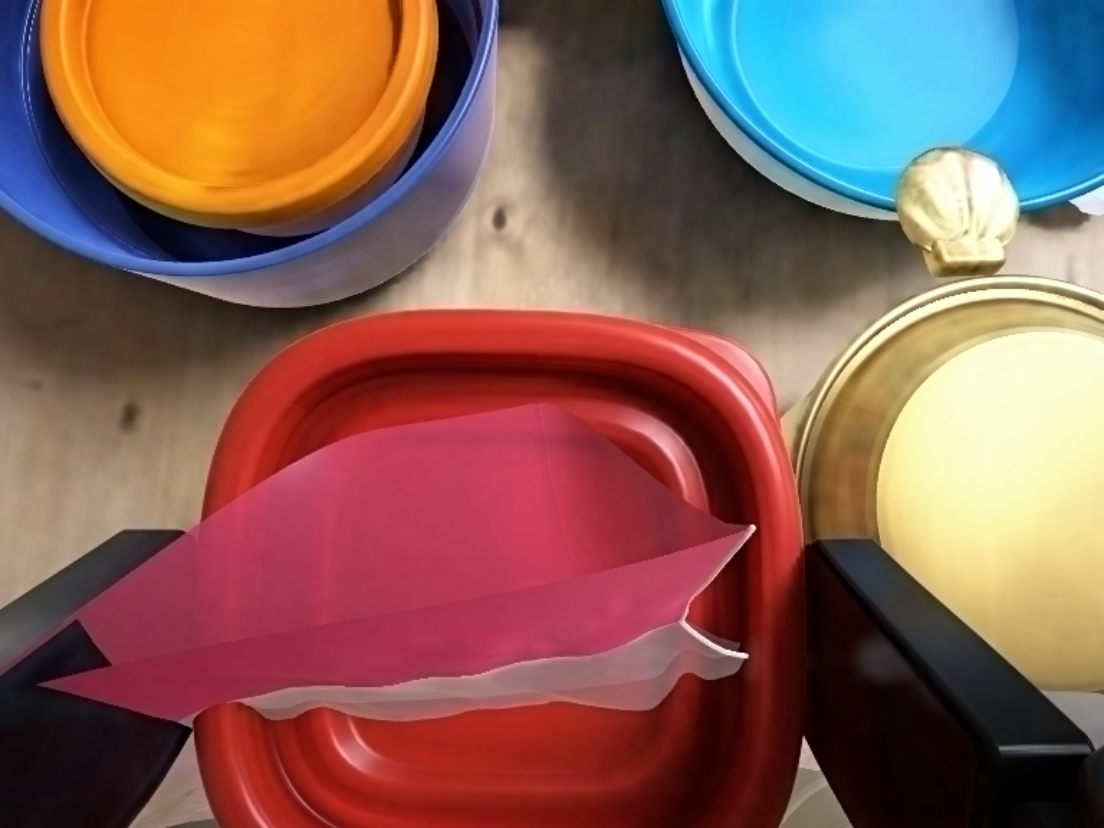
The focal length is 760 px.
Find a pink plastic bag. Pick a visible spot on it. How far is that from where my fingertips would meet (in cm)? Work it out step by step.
Where the fingertips would meet: at (506, 586), depth ≈ 9.3 cm
Pink plastic bag: at (503, 594), depth ≈ 5.9 cm
Forward = object depth - fingertip depth = 5.9 - 9.3 = -3.4 cm
Right of the fingertips ≈ 0.2 cm
Down from the fingertips ≈ -0.7 cm
Distance = √(forward² + right² + down²) = √((-3.4)² + 0.2² + (-0.7)²) = 3.5 cm
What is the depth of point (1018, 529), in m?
0.110
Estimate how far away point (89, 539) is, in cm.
18.0
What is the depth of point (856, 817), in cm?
6.9
